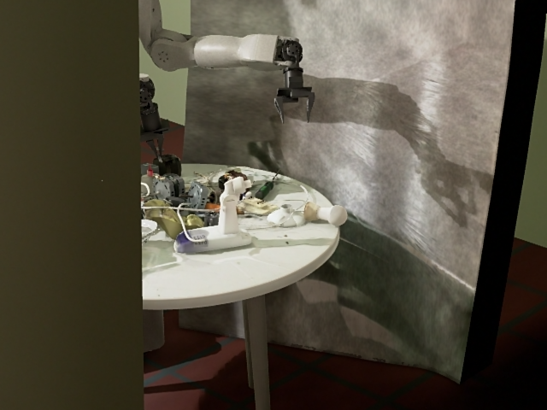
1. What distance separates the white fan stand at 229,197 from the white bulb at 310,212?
0.29 m
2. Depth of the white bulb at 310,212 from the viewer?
4.34 m
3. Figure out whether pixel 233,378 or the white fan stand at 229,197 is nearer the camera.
the white fan stand at 229,197
